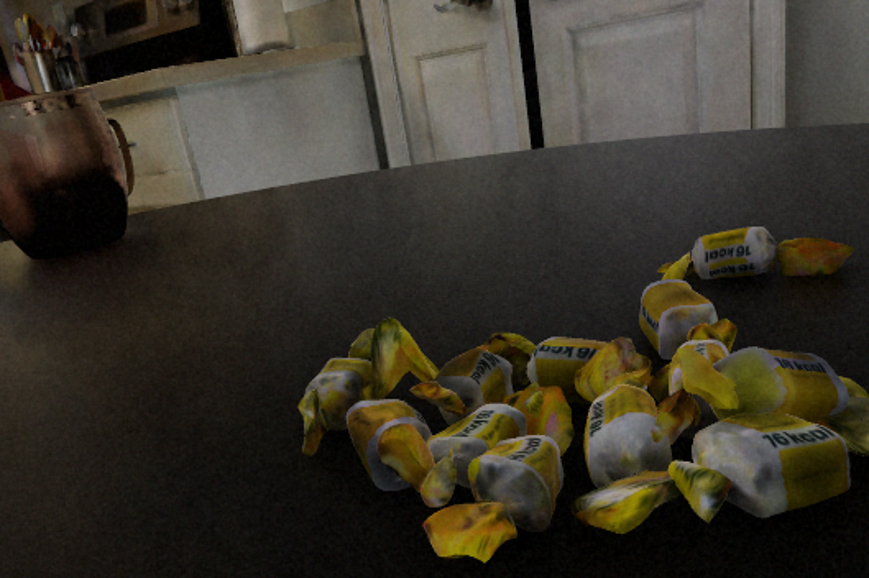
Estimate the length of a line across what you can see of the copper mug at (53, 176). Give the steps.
Actual size ≈ 10.1 cm
Opposite edges: (35, 95), (72, 254)
Size in the image = √((72 - 35)² + (254 - 95)²) = 163 px
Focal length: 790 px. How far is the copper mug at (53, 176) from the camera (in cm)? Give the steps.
Depth = focal length × actual size / size in the image = 790 × 10.1 / 163 = 49.0 cm
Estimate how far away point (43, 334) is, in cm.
34.6
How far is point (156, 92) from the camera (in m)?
1.735
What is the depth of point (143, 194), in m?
1.887
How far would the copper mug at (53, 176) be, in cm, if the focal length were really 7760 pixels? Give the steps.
Depth = focal length × actual size / size in the image = 7760 × 10.1 / 163 = 480.8 cm
